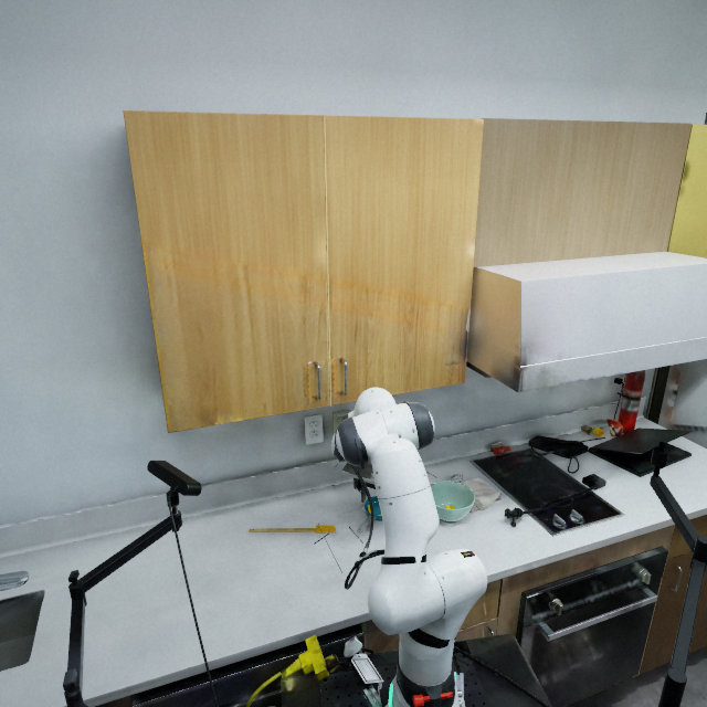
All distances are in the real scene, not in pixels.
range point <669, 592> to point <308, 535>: 1.40m
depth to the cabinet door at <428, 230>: 1.45m
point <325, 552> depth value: 1.66m
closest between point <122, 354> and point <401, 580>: Point <401, 580>
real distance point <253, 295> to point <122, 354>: 0.55m
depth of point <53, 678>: 1.26m
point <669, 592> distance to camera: 1.99m
